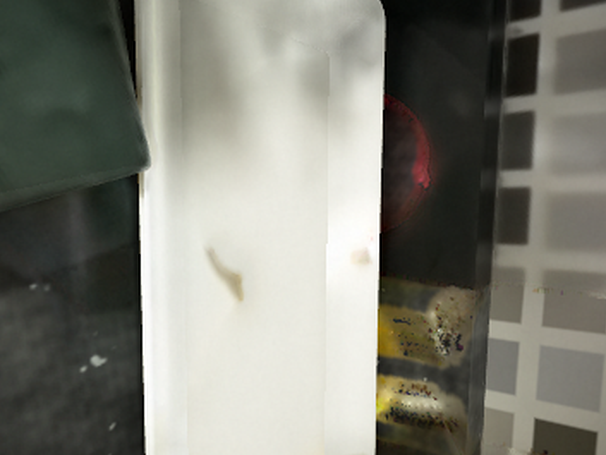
From where this photo was taken, how far away is the spot at pixel x=165, y=289?

15.2 cm

Which one is less deep in the scene, the spot at pixel x=253, y=19 or the spot at pixel x=98, y=57?

The spot at pixel x=98, y=57

dist the spot at pixel x=253, y=19 to the spot at pixel x=121, y=359?

12.3 cm

Estimate the camera's range to the spot at pixel x=127, y=184.

15.0 cm

Estimate depth: the spot at pixel x=19, y=189.

10.0 cm

